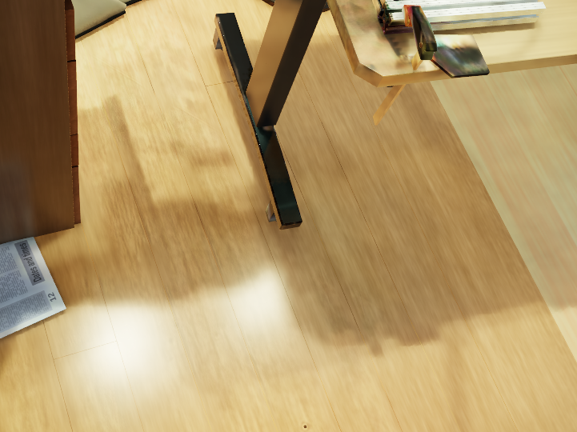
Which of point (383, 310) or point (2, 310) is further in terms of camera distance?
point (383, 310)

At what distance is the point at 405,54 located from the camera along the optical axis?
1.260 metres

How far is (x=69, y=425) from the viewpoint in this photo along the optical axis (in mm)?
1589

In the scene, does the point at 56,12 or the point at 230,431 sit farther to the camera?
the point at 230,431

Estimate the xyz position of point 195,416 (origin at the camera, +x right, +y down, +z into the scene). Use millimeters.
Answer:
(-200, 432, 1656)

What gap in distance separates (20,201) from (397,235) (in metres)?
0.924

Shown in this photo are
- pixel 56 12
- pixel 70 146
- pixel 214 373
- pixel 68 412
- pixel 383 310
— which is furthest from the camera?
pixel 383 310

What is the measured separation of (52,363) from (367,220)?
84.0cm

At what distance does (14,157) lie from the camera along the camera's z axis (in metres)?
1.425

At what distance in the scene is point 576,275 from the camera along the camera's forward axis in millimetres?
2045

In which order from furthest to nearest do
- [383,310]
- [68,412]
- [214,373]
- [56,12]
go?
[383,310], [214,373], [68,412], [56,12]

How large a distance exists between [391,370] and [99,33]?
3.780 feet

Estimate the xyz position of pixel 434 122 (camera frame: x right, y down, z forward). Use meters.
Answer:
(0.409, -0.262, 2.164)

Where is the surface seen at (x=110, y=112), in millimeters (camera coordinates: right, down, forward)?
(-450, -262, 1940)

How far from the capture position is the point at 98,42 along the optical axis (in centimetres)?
202.4

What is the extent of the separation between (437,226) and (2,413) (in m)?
1.136

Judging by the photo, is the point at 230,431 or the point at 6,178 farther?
the point at 230,431

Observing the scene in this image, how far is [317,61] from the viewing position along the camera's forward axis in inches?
85.27

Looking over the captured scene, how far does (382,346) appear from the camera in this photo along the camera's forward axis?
1.829 metres

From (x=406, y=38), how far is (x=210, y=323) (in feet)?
2.669

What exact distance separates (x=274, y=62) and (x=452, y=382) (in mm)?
856

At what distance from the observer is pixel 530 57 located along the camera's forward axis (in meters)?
1.323

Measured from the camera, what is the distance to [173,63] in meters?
2.050
